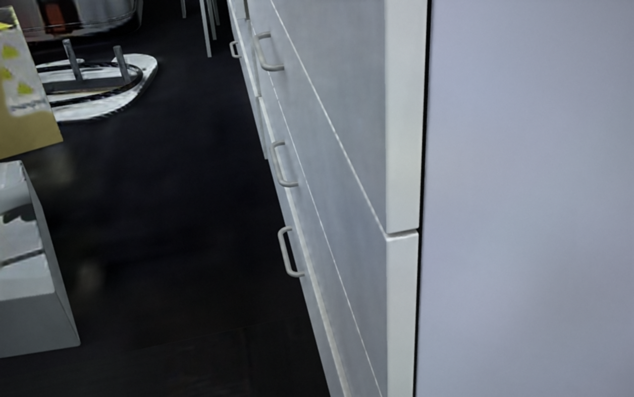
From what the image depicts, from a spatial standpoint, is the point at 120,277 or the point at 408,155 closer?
the point at 408,155

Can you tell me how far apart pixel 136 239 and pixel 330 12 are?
977 mm

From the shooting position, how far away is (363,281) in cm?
35.9

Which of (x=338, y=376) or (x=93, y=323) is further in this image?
(x=93, y=323)

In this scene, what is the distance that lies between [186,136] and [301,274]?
0.872 metres

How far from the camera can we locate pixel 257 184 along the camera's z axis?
1316 millimetres

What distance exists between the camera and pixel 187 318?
996mm

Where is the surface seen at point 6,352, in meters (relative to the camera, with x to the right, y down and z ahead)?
(-0.506, 0.250, 0.952)

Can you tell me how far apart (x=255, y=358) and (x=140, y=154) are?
2.459 ft

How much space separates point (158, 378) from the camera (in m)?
0.898

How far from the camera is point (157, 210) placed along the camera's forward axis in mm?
1267

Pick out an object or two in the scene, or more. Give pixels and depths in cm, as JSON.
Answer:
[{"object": "counter drawer", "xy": [382, 135], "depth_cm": 24.3}]

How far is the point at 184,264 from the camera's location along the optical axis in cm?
111.3

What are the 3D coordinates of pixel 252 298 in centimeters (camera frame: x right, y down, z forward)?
(-11.2, 17.5, 102.2)

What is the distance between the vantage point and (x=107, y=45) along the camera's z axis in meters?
2.160

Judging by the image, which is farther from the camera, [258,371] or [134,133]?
[134,133]

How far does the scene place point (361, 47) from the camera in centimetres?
25.2

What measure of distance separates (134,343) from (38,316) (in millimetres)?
153
